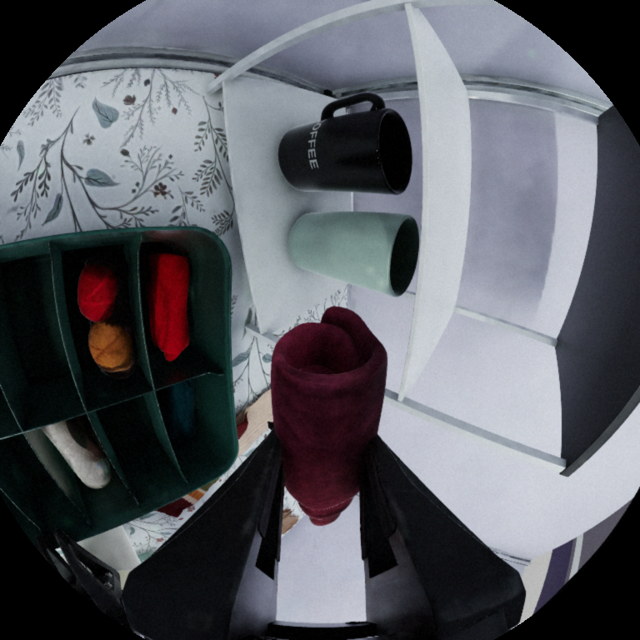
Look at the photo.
Question: Is the bright red rolled sock at (175, 277) or is the point at (269, 571) the farther one from the camera?
Answer: The bright red rolled sock at (175, 277)

Question: Is it more than 0.03m from the camera to the dark red rolled sock at (313, 382)?
Answer: Yep

Question: What is the depth separation between the point at (52, 417) and the pale green cup at (318, 236), the farther of the two, in m?
Answer: 0.145m

